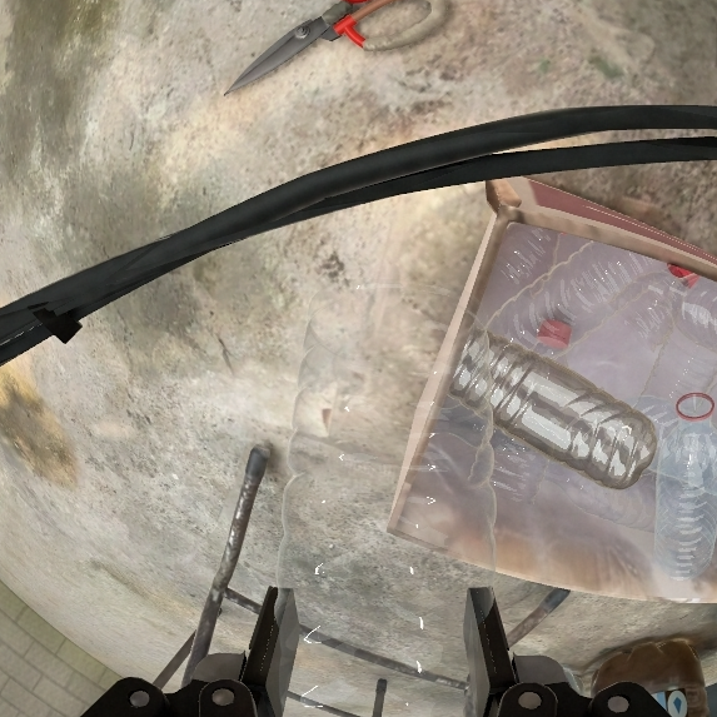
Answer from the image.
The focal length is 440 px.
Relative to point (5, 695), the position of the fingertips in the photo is higher.
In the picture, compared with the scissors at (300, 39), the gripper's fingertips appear lower.
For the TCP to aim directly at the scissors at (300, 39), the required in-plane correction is 8 cm to the left and 30 cm up.
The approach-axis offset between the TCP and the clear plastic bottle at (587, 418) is 16 cm.
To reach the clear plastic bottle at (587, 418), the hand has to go right.
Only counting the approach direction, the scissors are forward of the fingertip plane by 26 cm.
